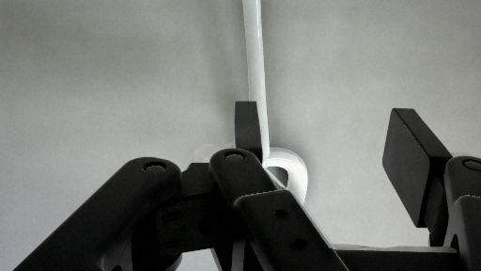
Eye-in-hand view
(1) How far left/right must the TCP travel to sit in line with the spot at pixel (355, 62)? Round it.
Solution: 0.03 m to the right, approximately.
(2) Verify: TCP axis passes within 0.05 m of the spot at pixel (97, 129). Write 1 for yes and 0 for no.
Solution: 0
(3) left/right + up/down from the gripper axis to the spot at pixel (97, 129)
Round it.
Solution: The gripper should go 0.10 m to the left and 0.04 m down.
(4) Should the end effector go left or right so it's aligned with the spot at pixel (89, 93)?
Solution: Left for the spot at pixel (89, 93).
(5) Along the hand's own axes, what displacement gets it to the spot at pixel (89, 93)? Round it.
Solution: The TCP reaches the spot at pixel (89, 93) after a tool-frame translation of 0.10 m to the left, 0.02 m down and 0.08 m forward.
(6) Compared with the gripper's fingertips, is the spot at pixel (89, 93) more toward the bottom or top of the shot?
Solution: The spot at pixel (89, 93) is closer to the top edge than the gripper's fingertips.
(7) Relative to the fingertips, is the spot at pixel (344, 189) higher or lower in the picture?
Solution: In the picture, the spot at pixel (344, 189) appears lower than the fingertips.
